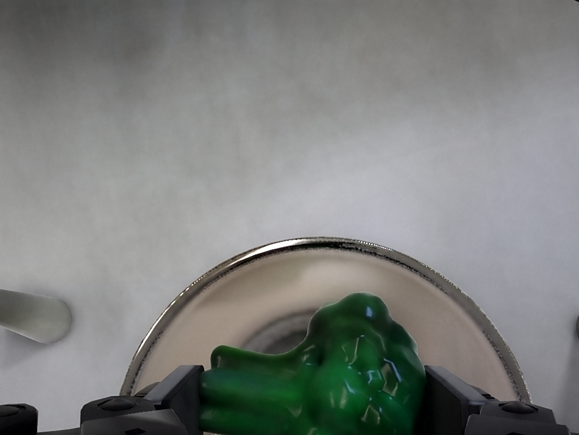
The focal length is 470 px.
Ranking pixel (x=193, y=296) and pixel (x=329, y=188) by depth, the farther comes out as pixel (x=329, y=188).
The camera's distance to pixel (x=428, y=34) comes out to 30.4 centimetres.
Measured from the camera, pixel (x=485, y=195) is 28.8 centimetres away.
The photo places pixel (x=567, y=102) at a depth of 29.5 centimetres.
From where the picture was taken, pixel (x=230, y=219) is about 29.0 centimetres away.
The z-distance from the camera to pixel (x=346, y=216) is 28.9 centimetres.
The actual distance between pixel (x=567, y=102) and pixel (x=485, y=195) is close to 8.1 centimetres.
